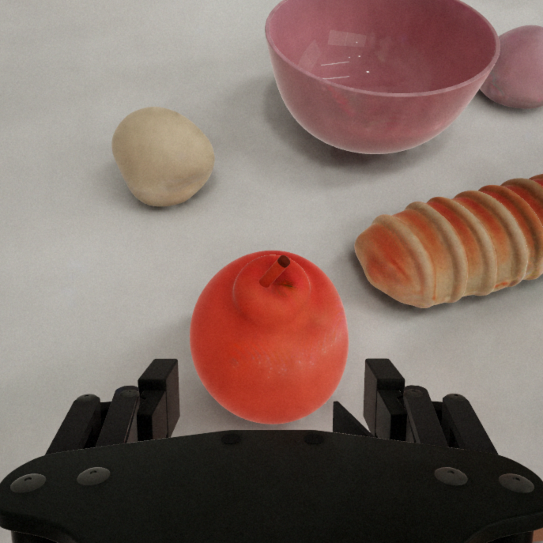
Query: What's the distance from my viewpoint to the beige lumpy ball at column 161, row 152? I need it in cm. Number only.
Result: 28.9
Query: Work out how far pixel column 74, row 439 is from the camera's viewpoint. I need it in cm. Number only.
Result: 10.0
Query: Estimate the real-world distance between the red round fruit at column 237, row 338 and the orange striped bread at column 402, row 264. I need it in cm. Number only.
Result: 10.7
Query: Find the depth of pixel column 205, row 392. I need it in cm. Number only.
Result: 24.3
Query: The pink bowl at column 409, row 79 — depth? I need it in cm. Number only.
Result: 38.2
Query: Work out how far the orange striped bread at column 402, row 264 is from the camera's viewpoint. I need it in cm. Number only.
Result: 25.0
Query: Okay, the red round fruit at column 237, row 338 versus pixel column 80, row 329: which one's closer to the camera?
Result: red round fruit at column 237, row 338
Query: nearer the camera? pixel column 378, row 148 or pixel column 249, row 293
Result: pixel column 249, row 293
